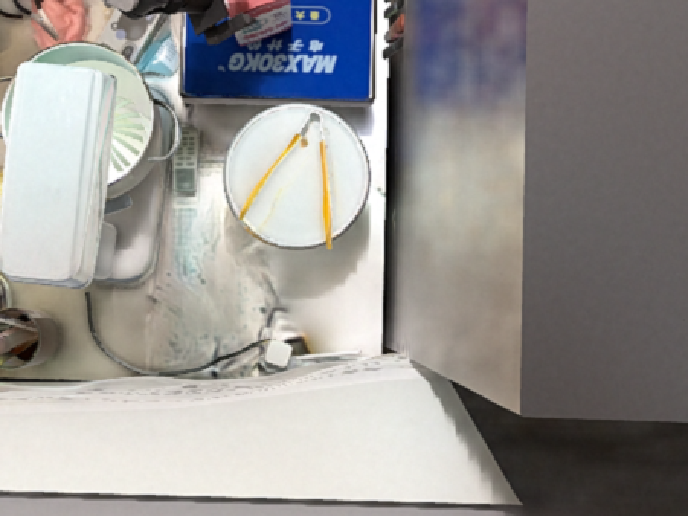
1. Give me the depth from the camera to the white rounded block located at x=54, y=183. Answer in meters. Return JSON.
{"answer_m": 1.48}
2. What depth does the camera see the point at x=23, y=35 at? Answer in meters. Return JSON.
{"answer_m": 1.88}
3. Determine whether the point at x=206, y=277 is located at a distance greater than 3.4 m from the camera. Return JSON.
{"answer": false}
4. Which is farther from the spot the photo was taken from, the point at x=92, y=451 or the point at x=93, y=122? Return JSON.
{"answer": "point at x=93, y=122"}
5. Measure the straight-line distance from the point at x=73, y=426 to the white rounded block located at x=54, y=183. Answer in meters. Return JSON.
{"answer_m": 0.43}
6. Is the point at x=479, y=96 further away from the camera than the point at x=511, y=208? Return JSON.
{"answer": true}
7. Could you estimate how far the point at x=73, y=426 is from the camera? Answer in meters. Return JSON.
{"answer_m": 1.17}
